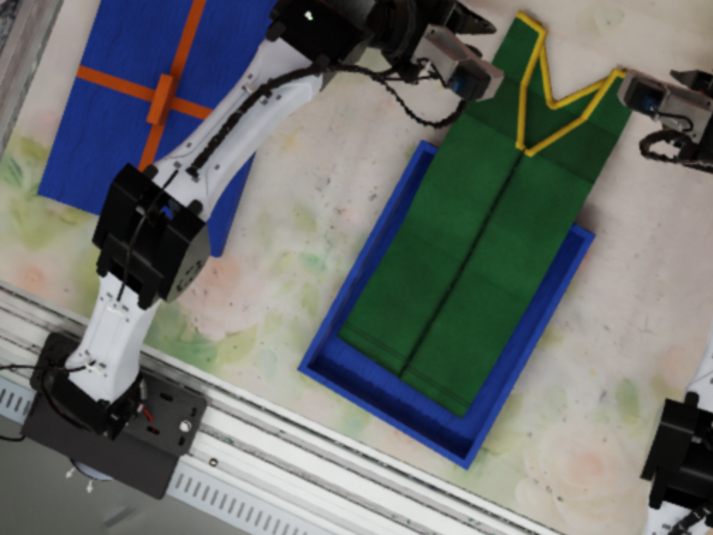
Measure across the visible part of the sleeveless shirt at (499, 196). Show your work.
Physical span ≈ 35.2 cm
Opposite edges: (400, 380), (554, 97)
Span in pixels = √((554 − 400)² + (380 − 97)²) = 322 px
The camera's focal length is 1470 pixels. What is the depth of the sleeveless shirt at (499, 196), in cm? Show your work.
Depth = focal length × physical span / span in pixels = 1470 × 35.2 / 322 = 160.7 cm
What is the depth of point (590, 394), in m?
1.590
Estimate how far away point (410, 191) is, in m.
1.632
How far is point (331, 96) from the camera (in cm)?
165.8
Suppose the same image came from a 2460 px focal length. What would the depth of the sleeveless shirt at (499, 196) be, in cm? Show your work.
Depth = focal length × physical span / span in pixels = 2460 × 35.2 / 322 = 268.9 cm
